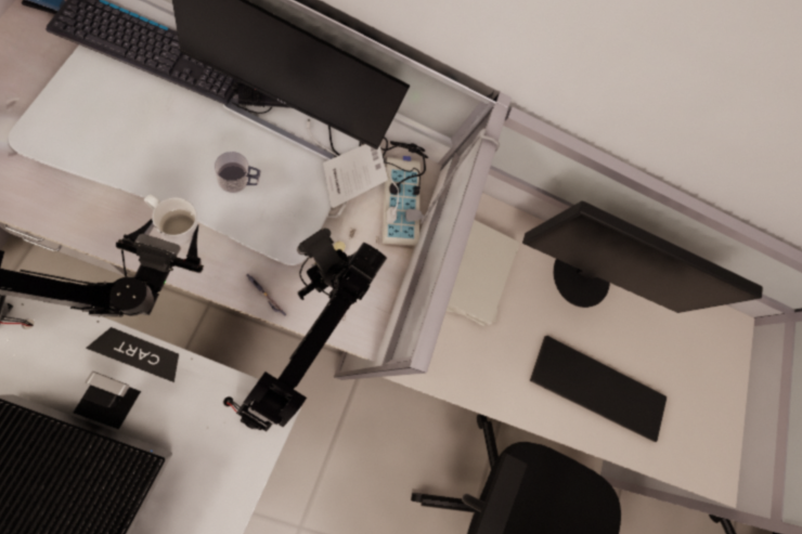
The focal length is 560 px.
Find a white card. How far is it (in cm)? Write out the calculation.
Pixel: (345, 184)
Edges: (345, 152), (363, 192)
Span in the image = √((363 - 345)² + (192 - 152)²) = 44 px
Actual span ≈ 11.9 cm
Depth = focal length × actual span / span in the image = 560 × 11.9 / 44 = 151.5 cm
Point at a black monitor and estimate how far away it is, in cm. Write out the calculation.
Pixel: (330, 90)
Edges: (172, 4), (393, 120)
Span in the image = √((393 - 172)² + (120 - 4)²) = 250 px
Actual span ≈ 54.5 cm
Depth = focal length × actual span / span in the image = 560 × 54.5 / 250 = 122.1 cm
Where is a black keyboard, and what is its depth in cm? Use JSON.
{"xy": [157, 46], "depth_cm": 144.6}
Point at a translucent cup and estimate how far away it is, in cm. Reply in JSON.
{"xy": [235, 173], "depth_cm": 141.1}
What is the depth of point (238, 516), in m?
1.26
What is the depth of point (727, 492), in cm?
171.1
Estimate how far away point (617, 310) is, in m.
1.77
